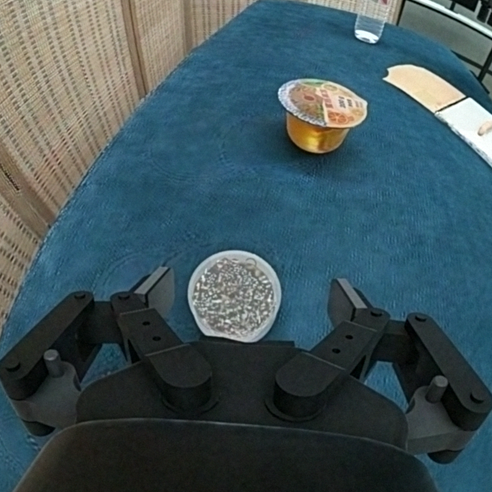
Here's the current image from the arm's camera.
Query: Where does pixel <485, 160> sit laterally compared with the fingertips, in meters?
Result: It comes to 0.359 meters right.
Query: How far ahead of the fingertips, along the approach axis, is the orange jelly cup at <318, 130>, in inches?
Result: Approx. 4.6 inches.
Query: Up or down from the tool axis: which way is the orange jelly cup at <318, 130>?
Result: Move up.
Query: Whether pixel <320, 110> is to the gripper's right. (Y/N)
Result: Y
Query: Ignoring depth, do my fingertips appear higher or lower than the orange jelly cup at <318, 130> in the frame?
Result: In the frame, the fingertips appear lower than the orange jelly cup at <318, 130>.
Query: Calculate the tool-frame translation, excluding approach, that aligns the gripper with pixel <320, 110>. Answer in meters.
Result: It's 0.061 meters right and 0.121 meters up.
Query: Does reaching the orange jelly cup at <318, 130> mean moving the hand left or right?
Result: My answer: right.
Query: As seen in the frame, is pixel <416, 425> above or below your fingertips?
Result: Pixel <416, 425> appears below the fingertips in the frame.
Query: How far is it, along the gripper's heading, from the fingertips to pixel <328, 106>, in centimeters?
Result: That'd be 12.4 centimeters.
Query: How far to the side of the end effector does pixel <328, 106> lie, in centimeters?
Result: 7.1 centimeters right.
